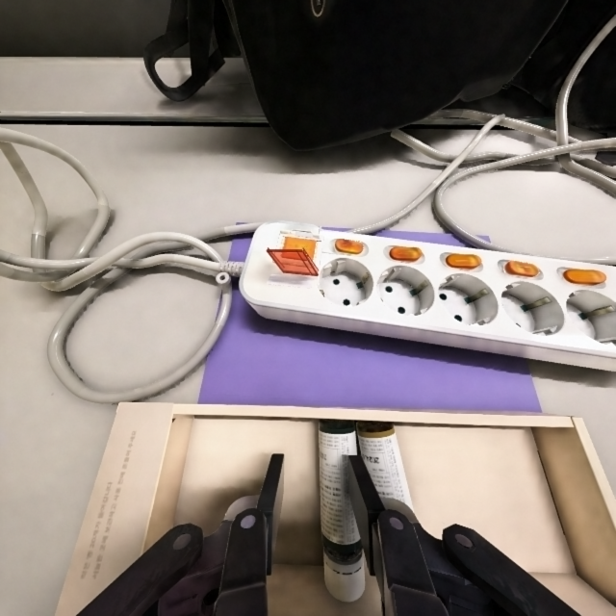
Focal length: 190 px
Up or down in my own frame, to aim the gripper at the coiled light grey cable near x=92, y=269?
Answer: up
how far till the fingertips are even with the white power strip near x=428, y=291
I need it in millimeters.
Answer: approximately 18 millimeters
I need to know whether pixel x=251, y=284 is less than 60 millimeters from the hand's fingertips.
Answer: no
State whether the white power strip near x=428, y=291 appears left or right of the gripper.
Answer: right
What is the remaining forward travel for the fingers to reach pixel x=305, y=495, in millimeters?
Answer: approximately 22 millimeters
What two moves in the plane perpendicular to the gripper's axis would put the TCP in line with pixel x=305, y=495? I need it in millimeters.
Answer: 7 millimeters to the left; 28 millimeters down
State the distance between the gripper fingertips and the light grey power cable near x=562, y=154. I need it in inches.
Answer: approximately 16.2 inches
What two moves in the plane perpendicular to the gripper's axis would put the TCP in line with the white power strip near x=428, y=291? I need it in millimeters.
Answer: 82 millimeters to the right; 107 millimeters up
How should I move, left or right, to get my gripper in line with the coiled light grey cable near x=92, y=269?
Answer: left
